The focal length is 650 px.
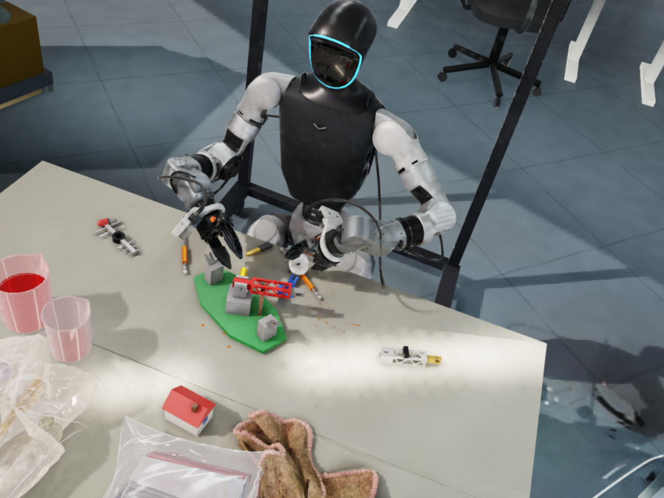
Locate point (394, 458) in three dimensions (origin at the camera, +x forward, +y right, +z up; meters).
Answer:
(1.091, 0.105, -0.353)

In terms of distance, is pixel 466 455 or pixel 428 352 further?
pixel 428 352

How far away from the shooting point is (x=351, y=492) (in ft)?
3.378

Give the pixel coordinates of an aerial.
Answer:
(132, 249)

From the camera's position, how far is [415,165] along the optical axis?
4.220 feet

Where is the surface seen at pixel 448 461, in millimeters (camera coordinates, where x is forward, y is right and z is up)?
(1103, 199, -363)

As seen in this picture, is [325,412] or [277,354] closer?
[325,412]

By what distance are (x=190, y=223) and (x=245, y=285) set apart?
152 millimetres

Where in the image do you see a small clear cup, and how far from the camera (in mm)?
(70, 327), 1155 mm

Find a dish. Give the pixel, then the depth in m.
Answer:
(302,267), 1.360 m

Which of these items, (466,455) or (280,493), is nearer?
(280,493)

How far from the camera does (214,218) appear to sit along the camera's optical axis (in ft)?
4.082

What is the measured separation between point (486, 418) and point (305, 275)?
465mm

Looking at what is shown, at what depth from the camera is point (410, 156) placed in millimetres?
1286

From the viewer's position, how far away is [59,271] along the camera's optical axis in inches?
49.99

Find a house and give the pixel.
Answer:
(190, 409)

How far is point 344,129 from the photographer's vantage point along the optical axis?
1305 millimetres

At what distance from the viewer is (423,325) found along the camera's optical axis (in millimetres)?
1325

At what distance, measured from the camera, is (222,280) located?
1.309 m

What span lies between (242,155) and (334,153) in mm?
220

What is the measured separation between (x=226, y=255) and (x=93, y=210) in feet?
1.183
